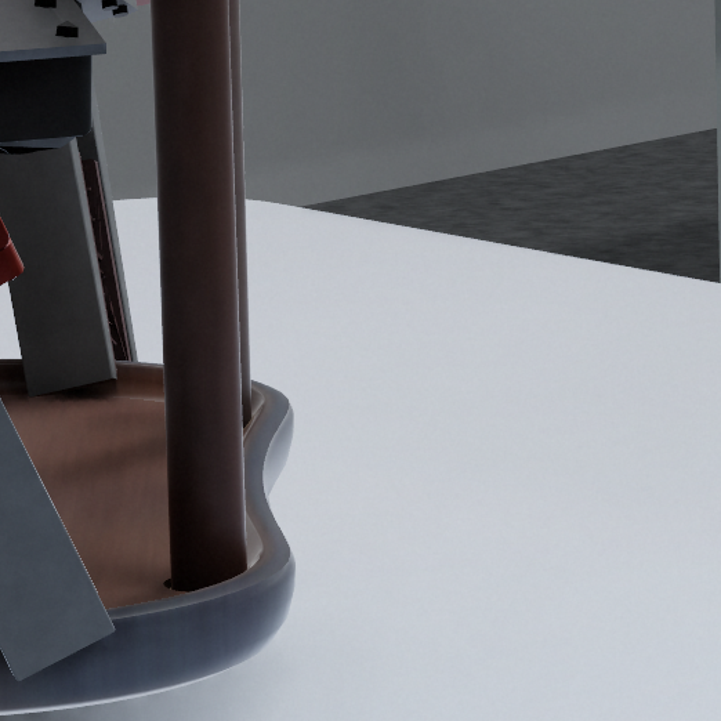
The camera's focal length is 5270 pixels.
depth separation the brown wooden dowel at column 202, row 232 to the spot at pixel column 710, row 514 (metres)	0.277
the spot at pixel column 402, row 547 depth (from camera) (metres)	1.263
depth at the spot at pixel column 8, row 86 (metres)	0.930
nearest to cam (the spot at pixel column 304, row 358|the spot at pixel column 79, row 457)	spot at pixel column 79, row 457
